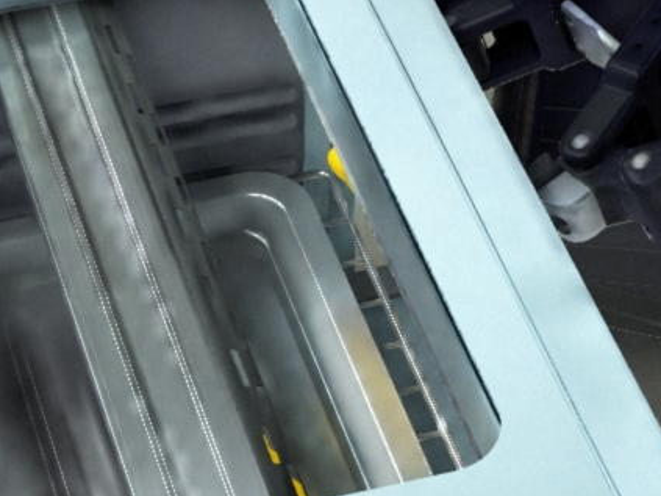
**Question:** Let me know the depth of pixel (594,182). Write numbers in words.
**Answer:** Seventy-three centimetres

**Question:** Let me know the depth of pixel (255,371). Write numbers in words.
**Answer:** Sixty-six centimetres

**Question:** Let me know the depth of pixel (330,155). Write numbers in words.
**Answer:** Seventy-six centimetres

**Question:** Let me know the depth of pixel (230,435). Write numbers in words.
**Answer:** Sixty-four centimetres

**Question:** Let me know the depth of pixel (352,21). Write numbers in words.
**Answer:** Seventy-two centimetres

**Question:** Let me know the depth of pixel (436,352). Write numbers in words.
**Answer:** Sixty-five centimetres

